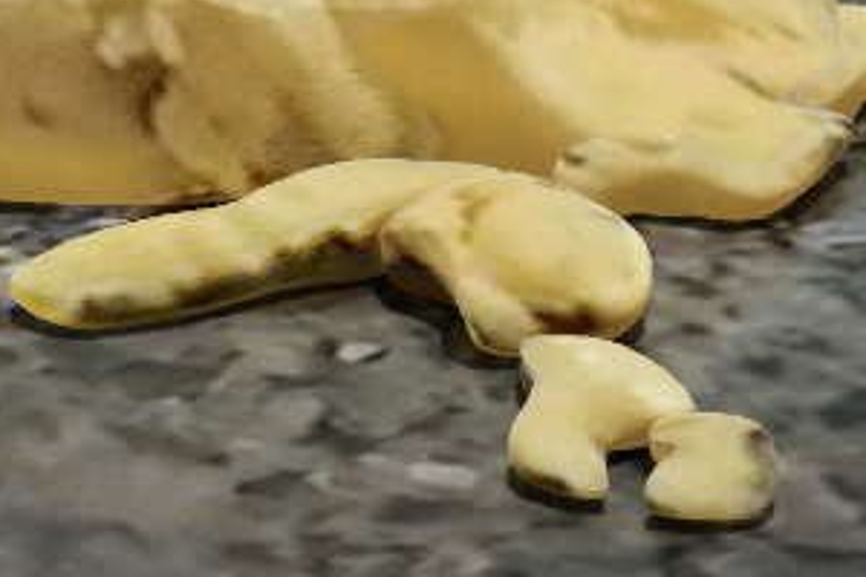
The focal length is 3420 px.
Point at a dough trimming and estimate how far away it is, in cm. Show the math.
Location: (561, 281)
Edge pixels: (431, 193), (618, 334)
Span in the image = √((618 − 431)² + (334 − 193)²) = 234 px
Physical span ≈ 3.1 cm
Distance = focal length × physical span / span in the image = 3420 × 3.1 / 234 = 45.3 cm
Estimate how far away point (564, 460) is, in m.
0.385
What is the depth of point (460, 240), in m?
0.419
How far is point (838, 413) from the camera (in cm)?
40.7
